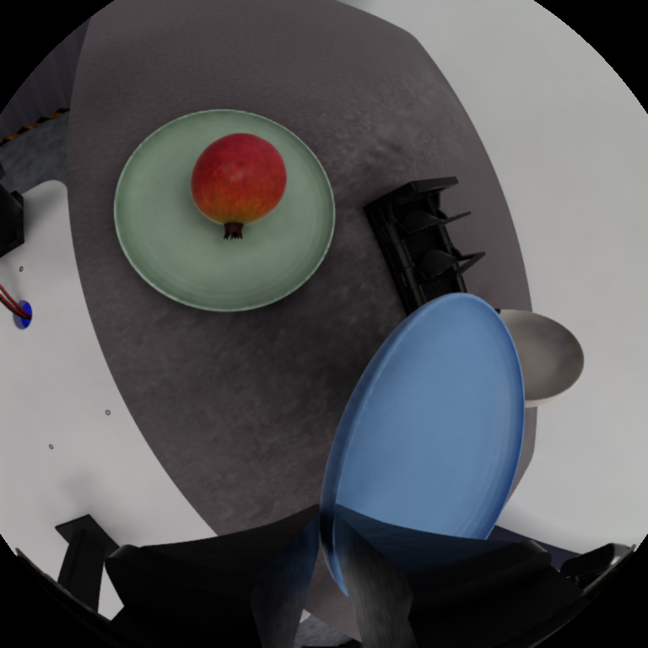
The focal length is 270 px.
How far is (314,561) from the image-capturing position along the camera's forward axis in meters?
0.066

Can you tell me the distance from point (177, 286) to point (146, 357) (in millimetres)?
66

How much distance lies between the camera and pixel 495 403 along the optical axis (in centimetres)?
18.4

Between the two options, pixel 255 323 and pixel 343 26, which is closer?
pixel 255 323

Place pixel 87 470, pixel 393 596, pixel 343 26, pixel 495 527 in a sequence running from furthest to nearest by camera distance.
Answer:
pixel 495 527
pixel 343 26
pixel 87 470
pixel 393 596

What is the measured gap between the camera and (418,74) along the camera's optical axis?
42.0 centimetres

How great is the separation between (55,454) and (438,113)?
83.9 cm

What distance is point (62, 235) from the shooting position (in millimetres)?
143

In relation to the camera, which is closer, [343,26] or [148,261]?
[148,261]

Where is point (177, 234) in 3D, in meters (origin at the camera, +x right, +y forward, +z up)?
(-0.125, 0.195, 0.076)

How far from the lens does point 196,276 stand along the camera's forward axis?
7.98 inches

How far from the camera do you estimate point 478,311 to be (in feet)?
0.510

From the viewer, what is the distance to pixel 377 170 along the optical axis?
31.9 centimetres

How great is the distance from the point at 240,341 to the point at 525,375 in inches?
12.96

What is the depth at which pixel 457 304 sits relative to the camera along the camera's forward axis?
0.143 metres

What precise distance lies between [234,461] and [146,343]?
5.30 inches

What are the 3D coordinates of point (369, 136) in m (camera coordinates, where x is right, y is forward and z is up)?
(0.067, 0.317, 0.274)
